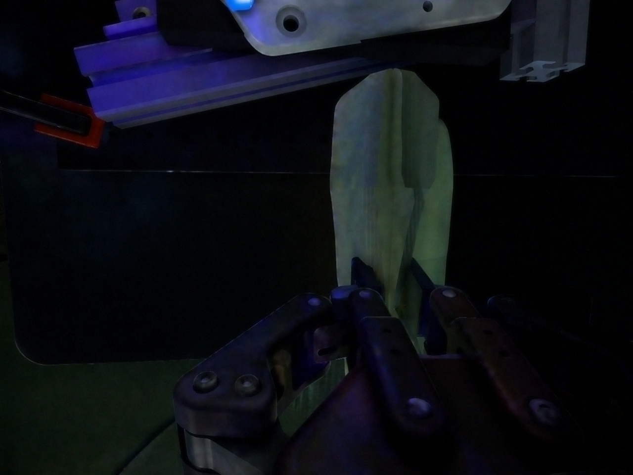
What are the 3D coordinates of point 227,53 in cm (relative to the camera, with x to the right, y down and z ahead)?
(-5.7, -11.7, 22.4)

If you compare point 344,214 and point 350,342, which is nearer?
point 350,342

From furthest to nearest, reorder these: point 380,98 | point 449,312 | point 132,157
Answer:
point 132,157, point 380,98, point 449,312

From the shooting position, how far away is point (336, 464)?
6.5 centimetres

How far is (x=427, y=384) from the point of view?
77mm

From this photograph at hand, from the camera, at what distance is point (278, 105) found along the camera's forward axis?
10.18 inches

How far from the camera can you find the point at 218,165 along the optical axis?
0.846 feet

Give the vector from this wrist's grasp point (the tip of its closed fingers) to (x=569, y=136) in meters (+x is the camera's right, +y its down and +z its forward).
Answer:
(0.178, -0.102, 0.119)

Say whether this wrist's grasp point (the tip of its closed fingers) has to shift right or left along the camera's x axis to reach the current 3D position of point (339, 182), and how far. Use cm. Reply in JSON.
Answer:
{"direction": "left", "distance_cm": 2.0}

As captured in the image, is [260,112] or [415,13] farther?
[260,112]

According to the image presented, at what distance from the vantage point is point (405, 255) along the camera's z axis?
152mm

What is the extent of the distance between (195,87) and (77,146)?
0.336 ft

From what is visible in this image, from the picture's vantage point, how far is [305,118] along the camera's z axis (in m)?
0.262

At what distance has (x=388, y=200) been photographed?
14.9 cm

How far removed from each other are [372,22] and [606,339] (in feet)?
0.604

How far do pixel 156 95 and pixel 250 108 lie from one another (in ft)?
0.222

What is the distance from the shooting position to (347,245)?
180 mm

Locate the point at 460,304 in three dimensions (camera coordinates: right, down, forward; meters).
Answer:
(0.049, 0.023, 0.119)

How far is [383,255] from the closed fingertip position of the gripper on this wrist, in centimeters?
2.3

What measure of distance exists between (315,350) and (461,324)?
4.7 centimetres

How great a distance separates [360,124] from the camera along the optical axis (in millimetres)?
153

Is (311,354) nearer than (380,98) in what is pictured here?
Yes

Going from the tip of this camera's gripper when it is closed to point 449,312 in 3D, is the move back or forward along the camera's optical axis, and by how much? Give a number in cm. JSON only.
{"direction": "back", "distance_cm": 5.8}

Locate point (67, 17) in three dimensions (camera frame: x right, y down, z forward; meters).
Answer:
(-0.167, -0.148, 0.235)

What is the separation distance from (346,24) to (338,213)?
0.346ft

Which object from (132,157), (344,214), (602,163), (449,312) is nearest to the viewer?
(449,312)

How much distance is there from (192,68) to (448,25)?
154mm
